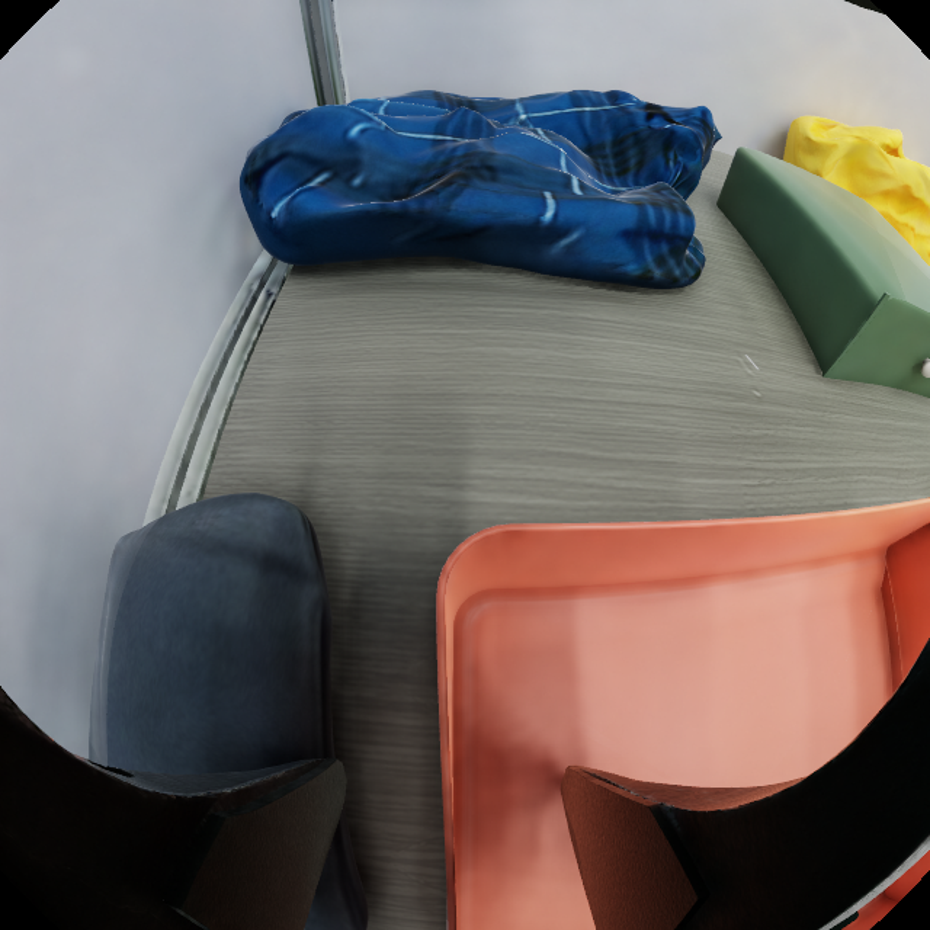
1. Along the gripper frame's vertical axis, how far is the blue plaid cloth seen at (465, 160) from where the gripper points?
You'd move 0.213 m up.
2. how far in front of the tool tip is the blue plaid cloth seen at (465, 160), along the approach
0.125 m more.
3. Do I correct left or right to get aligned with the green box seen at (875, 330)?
For the green box seen at (875, 330), it's right.
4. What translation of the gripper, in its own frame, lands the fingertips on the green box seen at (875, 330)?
It's 0.221 m right, 0.138 m up and 0.076 m forward in the gripper's frame.
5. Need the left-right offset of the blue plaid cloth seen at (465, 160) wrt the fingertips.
From here, 0.004 m right.
